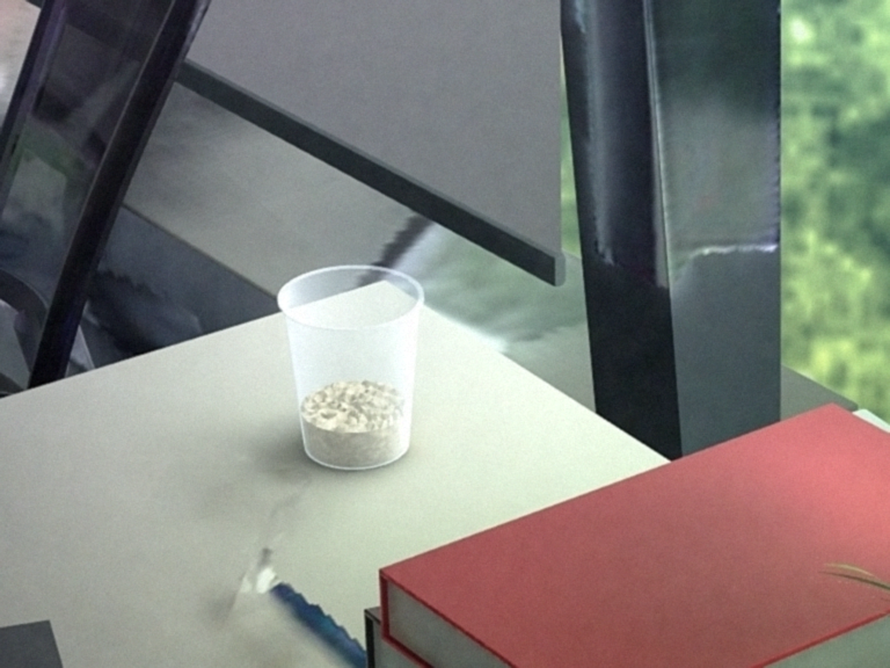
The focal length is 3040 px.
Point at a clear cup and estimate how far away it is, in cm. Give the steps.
Pixel: (355, 350)
Opposite edges: (351, 265), (351, 469)
Apparent size = 469 − 265 = 204 px
Physical size ≈ 11.3 cm
Depth = focal length × physical size ÷ apparent size = 3040 × 11.3 ÷ 204 = 168.4 cm
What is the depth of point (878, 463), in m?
1.441
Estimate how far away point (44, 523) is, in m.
1.611
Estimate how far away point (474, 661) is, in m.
1.323
